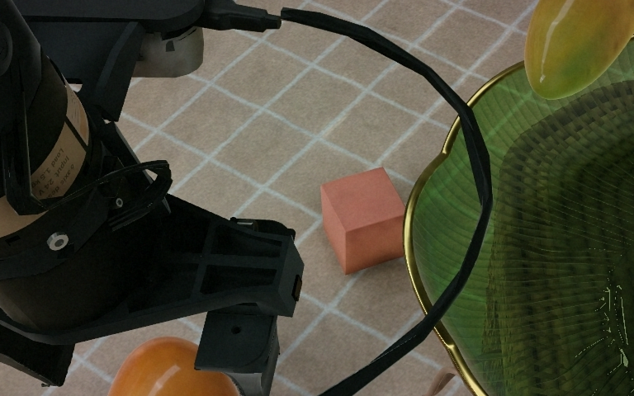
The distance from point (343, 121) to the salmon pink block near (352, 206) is 10.5 centimetres.
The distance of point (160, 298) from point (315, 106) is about 36.9 centimetres.
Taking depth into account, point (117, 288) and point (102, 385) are 24.6 centimetres apart.
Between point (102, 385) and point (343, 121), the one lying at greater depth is point (343, 121).
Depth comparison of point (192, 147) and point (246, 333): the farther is point (192, 147).
